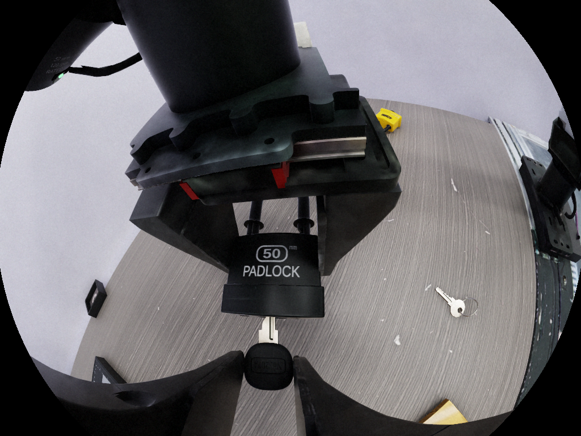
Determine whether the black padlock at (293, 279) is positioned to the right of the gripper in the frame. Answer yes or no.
Yes.
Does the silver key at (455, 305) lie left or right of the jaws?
To reach the silver key at (455, 305), the hand has to go right.
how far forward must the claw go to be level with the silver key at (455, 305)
Projected onto the approach axis, the distance from the fingertips to the silver key at (455, 305) comes to 0.05 meters.
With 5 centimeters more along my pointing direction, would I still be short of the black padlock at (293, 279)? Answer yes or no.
No.
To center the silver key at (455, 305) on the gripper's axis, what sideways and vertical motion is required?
To line the gripper up with the silver key at (455, 305) in its own frame, it should move 0.18 meters right and 0.04 meters down.
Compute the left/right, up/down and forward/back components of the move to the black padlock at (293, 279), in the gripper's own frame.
In the end effector's frame, the offset from the fingertips to the black padlock at (293, 279) is 0.01 meters right, 0.03 meters up and 0.03 meters forward.
